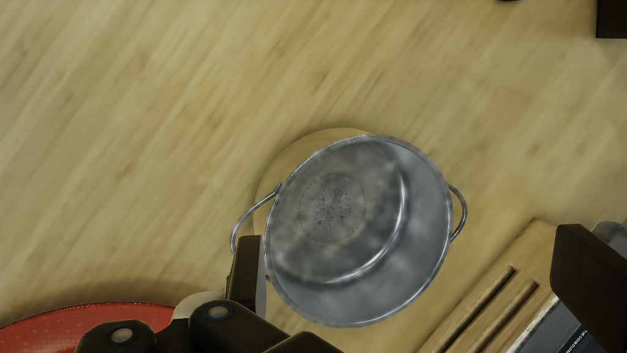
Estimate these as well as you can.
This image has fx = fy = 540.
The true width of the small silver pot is 126 mm.
